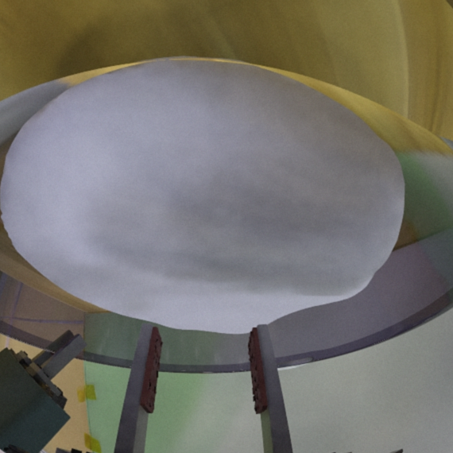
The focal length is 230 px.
Operator: Question for the scene: gripper goes 0.03 m ahead in its facing direction — is point (x=238, y=297) still beyond it?
a. Yes b. No
Robot: a
Operator: Determine the left-right offset of point (x=195, y=314) from the fingertips.
Robot: left 0.011 m
Operator: right shift needed to reach point (x=300, y=127)?
a. No b. Yes
Robot: b
Operator: In image terms, is point (x=238, y=297) left of the end effector?
a. No b. Yes
Robot: a
Operator: How much reach is still needed along the approach axis to get level with point (x=195, y=314)?
a. 0.069 m b. 0.032 m c. 0.145 m d. 0.309 m
Robot: a
